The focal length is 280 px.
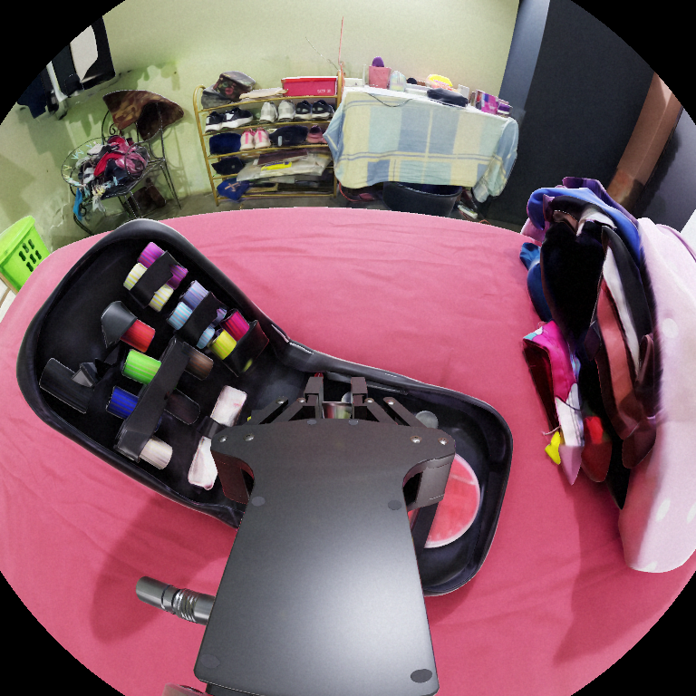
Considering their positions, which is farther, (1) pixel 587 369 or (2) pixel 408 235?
(2) pixel 408 235

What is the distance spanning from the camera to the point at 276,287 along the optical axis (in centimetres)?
22.6

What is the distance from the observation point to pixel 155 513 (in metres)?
0.13

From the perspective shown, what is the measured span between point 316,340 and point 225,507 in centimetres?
12.3

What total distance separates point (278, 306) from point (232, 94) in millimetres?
1725

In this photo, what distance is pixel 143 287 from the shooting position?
105 mm

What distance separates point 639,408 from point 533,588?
0.12 m

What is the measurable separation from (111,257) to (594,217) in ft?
0.99

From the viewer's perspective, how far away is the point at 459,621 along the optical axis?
0.10 metres

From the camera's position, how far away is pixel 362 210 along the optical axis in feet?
0.95

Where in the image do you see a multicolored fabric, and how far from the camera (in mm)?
(565, 449), 142 mm

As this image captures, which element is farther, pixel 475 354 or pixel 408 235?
pixel 408 235

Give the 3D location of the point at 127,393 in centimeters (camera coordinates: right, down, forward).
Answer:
(-9.7, 2.0, 9.8)

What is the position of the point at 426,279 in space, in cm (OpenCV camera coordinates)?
(6.7, -5.8, 23.1)

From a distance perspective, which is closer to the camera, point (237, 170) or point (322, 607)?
point (322, 607)

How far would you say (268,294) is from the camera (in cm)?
22.1

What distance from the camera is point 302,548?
0.174 ft

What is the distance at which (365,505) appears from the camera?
6.7 cm
